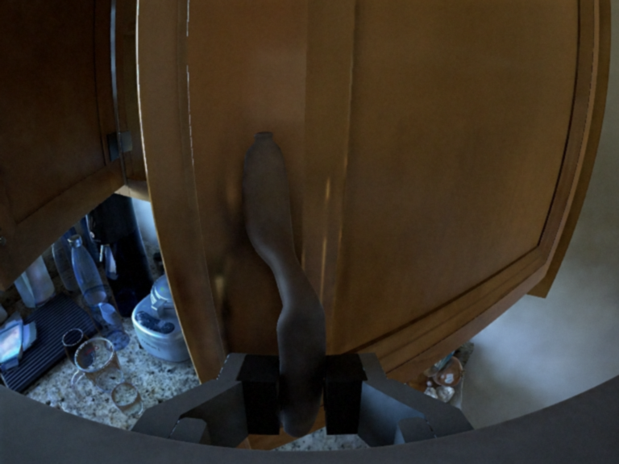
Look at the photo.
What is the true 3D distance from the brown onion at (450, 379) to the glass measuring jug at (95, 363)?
~926 millimeters
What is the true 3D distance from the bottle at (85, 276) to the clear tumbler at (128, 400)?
~440 millimeters
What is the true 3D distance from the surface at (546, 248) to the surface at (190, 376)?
~808 millimeters
